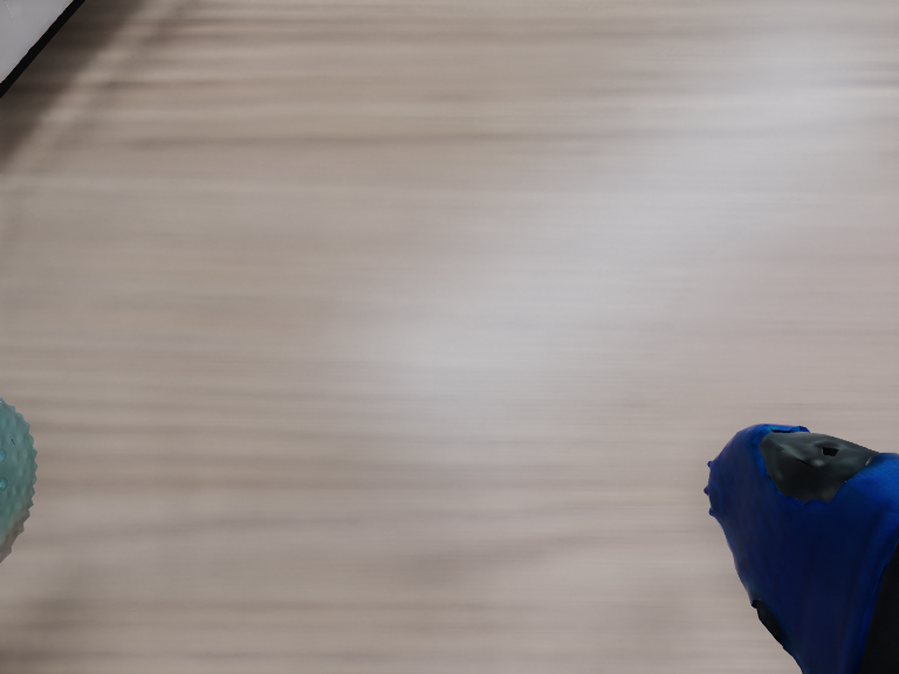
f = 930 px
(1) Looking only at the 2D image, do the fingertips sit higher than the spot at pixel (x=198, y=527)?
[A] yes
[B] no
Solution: A
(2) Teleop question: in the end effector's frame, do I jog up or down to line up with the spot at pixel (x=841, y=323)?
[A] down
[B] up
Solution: A
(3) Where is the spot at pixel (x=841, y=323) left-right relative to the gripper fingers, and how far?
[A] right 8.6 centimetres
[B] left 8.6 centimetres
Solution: A
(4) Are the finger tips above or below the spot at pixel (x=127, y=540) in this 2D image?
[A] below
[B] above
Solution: B
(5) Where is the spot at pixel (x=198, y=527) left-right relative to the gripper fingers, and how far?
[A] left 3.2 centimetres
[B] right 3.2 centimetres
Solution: A
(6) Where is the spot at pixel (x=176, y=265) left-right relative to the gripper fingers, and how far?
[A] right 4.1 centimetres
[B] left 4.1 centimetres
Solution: B
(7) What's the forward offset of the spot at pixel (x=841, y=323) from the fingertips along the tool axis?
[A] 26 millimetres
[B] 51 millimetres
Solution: B
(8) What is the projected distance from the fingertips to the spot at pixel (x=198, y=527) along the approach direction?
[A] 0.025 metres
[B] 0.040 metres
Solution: A
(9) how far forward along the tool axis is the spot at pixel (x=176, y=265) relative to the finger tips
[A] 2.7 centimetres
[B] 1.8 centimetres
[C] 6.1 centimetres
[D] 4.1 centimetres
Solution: C
